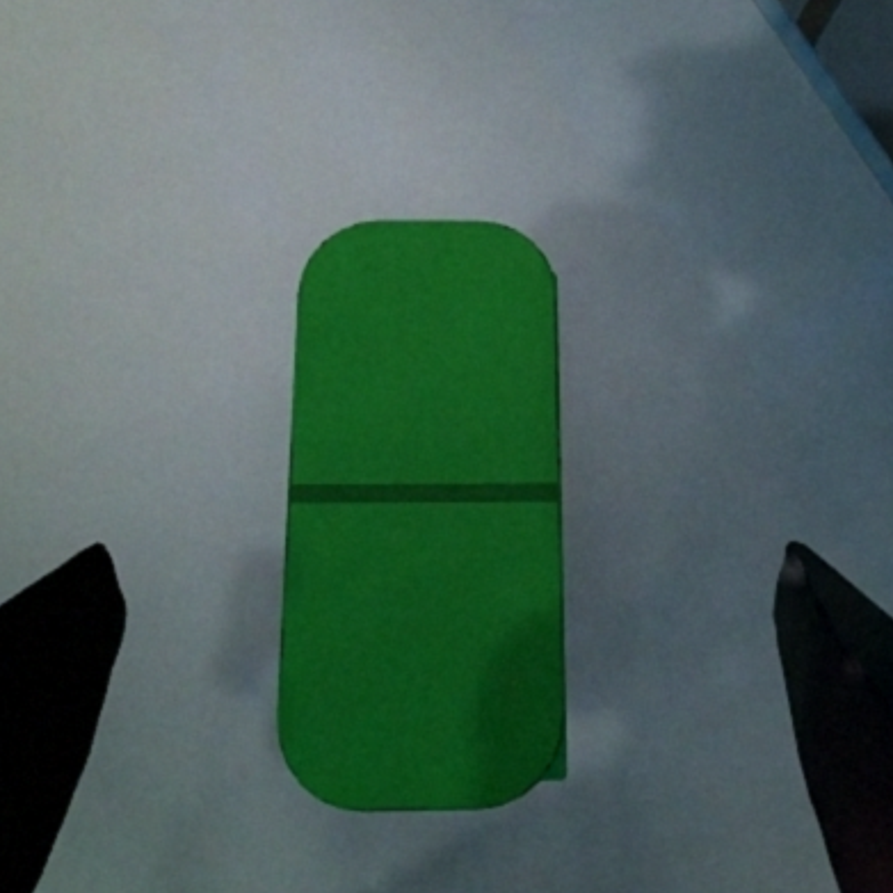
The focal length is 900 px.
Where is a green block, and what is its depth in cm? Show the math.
Position in the image: (391, 617)
Opposite edges: (421, 219), (421, 810)
Span in the image = 810 - 219 = 591 px
Actual span ≈ 5.9 cm
Distance = focal length · actual span / span in the image = 900 · 5.9 / 591 = 9.0 cm
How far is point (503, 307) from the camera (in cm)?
9.6
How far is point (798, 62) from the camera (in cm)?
16.8
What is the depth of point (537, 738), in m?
0.086
